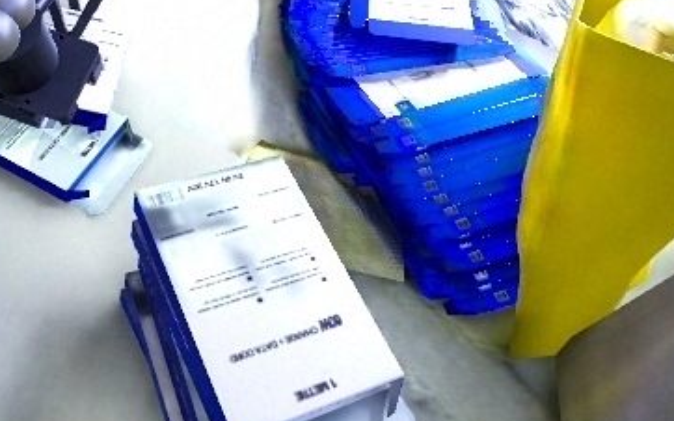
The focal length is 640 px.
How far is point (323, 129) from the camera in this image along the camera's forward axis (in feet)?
2.070

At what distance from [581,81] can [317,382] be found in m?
0.250

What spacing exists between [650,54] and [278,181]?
0.229 metres

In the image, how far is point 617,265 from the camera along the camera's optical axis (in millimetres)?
523

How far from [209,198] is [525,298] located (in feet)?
0.896

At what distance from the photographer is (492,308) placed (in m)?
0.579

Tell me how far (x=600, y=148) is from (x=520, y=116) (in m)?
0.183

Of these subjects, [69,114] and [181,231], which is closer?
[181,231]

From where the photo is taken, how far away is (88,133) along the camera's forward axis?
1.712ft

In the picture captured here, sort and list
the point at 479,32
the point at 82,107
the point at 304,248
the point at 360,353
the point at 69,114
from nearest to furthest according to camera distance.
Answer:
the point at 360,353 → the point at 304,248 → the point at 69,114 → the point at 82,107 → the point at 479,32

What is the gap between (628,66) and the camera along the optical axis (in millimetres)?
428

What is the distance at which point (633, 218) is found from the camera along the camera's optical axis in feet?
1.614

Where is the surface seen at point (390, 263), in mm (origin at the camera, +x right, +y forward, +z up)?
(41, 578, -45)

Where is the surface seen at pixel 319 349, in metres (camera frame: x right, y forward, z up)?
(-0.012, 0.351, -0.074)

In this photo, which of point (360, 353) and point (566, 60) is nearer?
point (360, 353)

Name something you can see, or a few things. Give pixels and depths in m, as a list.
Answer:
- yellow bag (604, 192): 0.476 m

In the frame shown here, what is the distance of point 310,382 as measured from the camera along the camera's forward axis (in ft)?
1.113

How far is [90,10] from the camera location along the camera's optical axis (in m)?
0.538
